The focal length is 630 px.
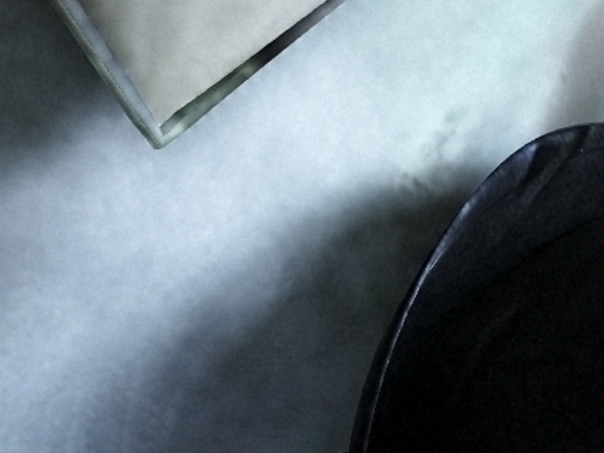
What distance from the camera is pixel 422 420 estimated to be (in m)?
0.16

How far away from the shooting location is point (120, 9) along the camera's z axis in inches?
5.58

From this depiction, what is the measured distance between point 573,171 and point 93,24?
0.446ft

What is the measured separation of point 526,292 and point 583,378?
0.03m

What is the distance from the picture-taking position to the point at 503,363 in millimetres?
152

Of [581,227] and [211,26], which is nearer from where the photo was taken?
[211,26]

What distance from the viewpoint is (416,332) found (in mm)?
171

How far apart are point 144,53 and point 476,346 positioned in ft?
0.35

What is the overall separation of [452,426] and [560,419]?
29 millimetres

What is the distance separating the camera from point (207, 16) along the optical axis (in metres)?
0.15

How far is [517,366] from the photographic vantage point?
0.15 meters

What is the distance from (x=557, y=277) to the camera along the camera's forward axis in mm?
161

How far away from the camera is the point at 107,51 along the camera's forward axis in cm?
14.6

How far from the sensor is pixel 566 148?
0.18 metres

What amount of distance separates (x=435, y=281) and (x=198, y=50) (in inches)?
3.38

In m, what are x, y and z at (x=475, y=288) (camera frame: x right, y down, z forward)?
(0.048, 0.017, 0.175)

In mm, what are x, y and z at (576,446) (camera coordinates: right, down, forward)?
(58, 47, 131)

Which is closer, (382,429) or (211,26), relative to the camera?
(211,26)

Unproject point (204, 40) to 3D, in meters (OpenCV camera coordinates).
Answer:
(-0.023, -0.044, 0.149)

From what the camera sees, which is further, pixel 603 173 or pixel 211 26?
pixel 603 173

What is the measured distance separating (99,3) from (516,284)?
0.12 m
